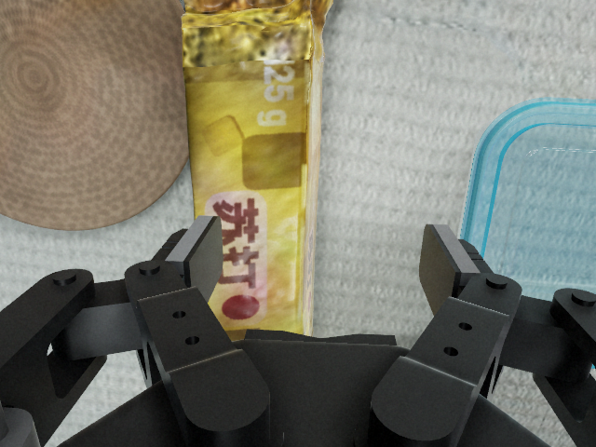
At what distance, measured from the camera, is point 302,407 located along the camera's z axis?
73mm

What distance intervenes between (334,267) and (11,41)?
0.646 ft

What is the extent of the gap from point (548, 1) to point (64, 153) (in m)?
0.24

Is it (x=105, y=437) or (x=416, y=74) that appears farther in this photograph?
(x=416, y=74)

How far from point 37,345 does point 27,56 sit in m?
0.18

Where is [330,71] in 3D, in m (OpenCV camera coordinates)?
(0.016, -0.073, 0.214)

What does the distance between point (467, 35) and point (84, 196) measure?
0.21m

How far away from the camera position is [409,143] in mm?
224

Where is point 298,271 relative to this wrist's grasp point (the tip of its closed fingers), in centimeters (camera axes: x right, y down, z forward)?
(-0.8, 1.5, 5.0)

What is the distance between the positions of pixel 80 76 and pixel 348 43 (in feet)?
0.43

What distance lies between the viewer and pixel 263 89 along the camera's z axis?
0.18m

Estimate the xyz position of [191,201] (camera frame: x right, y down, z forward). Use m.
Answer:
(-0.058, -0.012, 0.246)

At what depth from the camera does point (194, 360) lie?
0.07 metres

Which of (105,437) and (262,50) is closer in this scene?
(105,437)

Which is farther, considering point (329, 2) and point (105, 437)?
point (329, 2)

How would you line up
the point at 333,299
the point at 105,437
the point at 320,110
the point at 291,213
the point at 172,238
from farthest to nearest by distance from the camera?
1. the point at 333,299
2. the point at 320,110
3. the point at 291,213
4. the point at 172,238
5. the point at 105,437

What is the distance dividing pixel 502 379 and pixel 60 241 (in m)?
0.28

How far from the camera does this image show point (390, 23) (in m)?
0.20

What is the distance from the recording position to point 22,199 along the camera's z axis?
0.25 m

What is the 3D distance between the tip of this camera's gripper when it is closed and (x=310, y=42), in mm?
79

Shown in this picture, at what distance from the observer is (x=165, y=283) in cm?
10.7

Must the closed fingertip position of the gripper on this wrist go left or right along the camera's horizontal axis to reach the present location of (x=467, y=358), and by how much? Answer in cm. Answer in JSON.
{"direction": "right", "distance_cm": 2.1}

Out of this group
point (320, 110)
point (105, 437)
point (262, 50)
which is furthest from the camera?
point (320, 110)

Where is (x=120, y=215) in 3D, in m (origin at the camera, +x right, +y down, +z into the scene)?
(-0.096, -0.004, 0.246)

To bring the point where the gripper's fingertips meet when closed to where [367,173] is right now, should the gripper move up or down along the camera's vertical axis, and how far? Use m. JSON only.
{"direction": "up", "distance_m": 0.033}

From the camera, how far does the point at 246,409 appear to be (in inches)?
2.41

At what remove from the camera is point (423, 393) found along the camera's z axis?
0.06 meters
